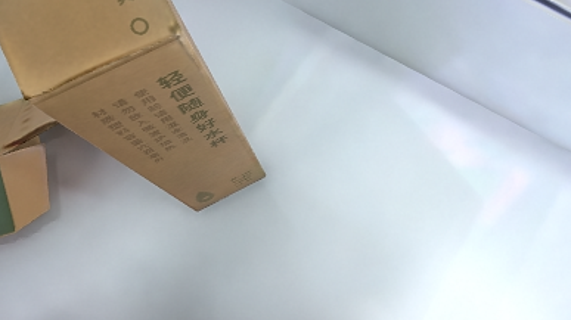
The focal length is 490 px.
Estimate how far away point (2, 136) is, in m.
0.362
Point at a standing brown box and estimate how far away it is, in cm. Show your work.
Location: (117, 25)
Endpoints: (41, 111), (188, 31)
Span in pixels = √((188 - 41)² + (111 - 31)²) = 167 px
True span ≈ 6.2 cm
Depth = focal length · true span / span in pixels = 490 · 6.2 / 167 = 18.2 cm
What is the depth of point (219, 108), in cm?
24.3
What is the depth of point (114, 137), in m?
0.221
